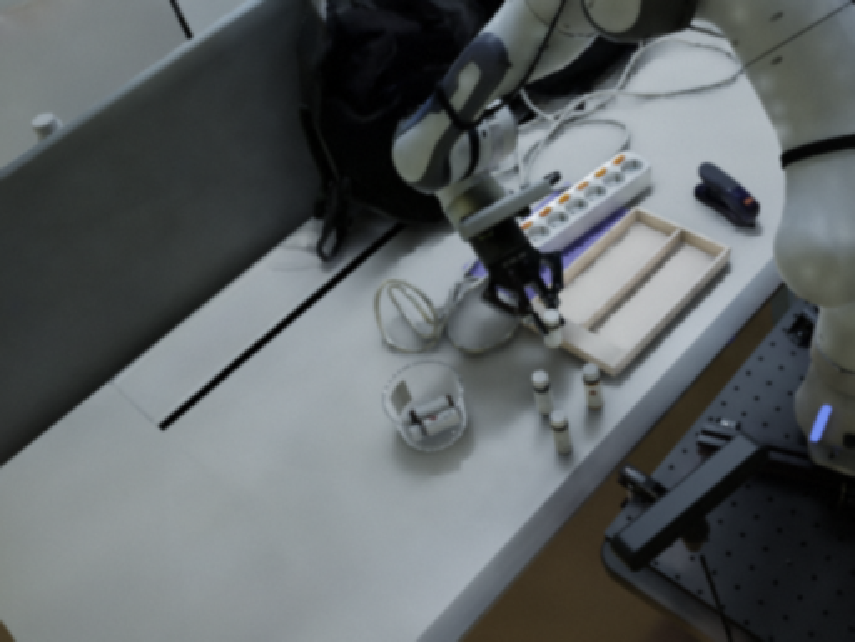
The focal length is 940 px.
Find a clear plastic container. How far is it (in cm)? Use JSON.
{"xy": [409, 390], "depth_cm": 138.1}
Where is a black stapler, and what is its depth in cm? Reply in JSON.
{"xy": [728, 201], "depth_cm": 148.3}
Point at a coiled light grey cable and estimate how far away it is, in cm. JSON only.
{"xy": [450, 303], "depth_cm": 148.2}
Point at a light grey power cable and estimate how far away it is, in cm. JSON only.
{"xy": [630, 64], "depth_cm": 181.1}
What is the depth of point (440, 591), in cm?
119.4
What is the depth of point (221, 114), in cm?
153.0
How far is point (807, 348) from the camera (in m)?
1.272
